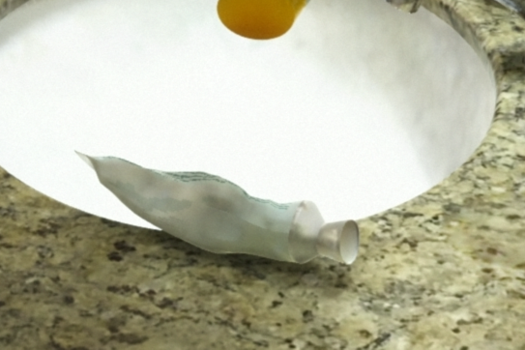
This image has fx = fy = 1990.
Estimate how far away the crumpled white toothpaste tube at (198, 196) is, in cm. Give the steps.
Actual span ≈ 4.0 cm
Opposite edges: (186, 241), (205, 172)
Apparent span = √((205 − 186)² + (241 − 172)²) = 72 px
Distance = focal length × actual span ÷ apparent span = 1990 × 4.0 ÷ 72 = 110.6 cm
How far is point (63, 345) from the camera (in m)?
1.00
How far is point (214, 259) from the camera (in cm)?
107.6
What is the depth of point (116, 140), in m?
1.42
